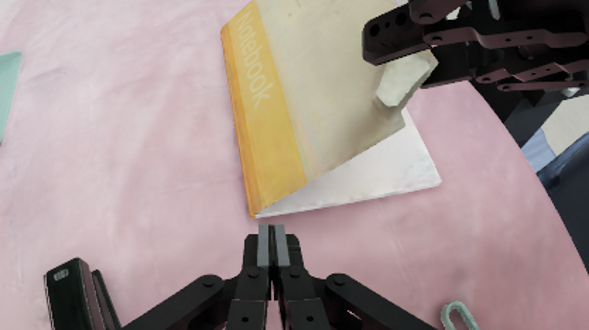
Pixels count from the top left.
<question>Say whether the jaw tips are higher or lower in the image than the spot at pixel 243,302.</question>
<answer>The jaw tips are higher in the image.</answer>
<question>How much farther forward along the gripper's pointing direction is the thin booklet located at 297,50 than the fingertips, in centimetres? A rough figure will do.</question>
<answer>Something like 11 cm.</answer>
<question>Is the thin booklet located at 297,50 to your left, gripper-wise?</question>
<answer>no</answer>
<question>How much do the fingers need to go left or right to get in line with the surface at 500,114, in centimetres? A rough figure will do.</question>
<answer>29 cm right to line up with the surface at 500,114.</answer>
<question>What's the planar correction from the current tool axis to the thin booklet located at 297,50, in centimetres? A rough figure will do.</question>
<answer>The sideways and vertical offset from the gripper's axis to the thin booklet located at 297,50 is 2 cm right and 9 cm up.</answer>
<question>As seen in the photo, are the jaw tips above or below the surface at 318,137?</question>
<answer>The jaw tips appear below the surface at 318,137 in the photo.</answer>
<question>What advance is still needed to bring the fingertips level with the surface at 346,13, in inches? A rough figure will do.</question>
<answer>Roughly 4 in.</answer>
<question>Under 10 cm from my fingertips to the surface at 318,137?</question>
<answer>yes</answer>
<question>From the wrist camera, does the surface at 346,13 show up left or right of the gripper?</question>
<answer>I'm going with right.</answer>
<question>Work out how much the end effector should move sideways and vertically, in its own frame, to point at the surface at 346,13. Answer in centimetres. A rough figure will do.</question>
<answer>To line the gripper up with the surface at 346,13 in its own frame, it should move 6 cm right and 12 cm up.</answer>
